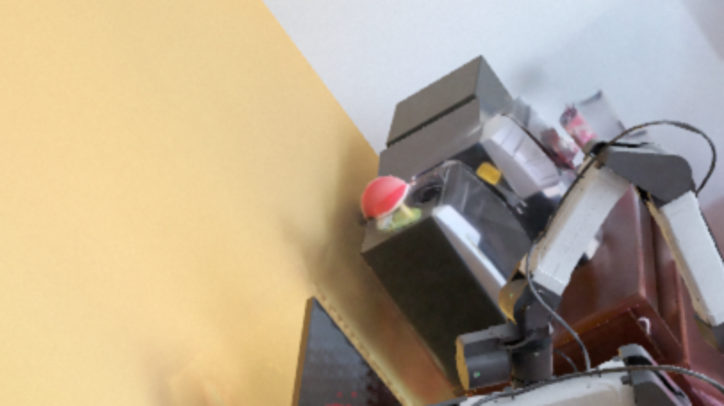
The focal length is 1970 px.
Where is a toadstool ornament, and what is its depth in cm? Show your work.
Position in the image: (387, 193)
Edge pixels: (376, 178), (400, 229)
Span in the image = sqrt((400 - 376)^2 + (229 - 178)^2) = 56 px
Real span: about 9.1 cm
Distance from the camera = focal length * real span / span in the image = 1970 * 9.1 / 56 = 320.1 cm
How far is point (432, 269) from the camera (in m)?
3.192
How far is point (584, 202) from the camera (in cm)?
261.1
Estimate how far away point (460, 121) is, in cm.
341.6
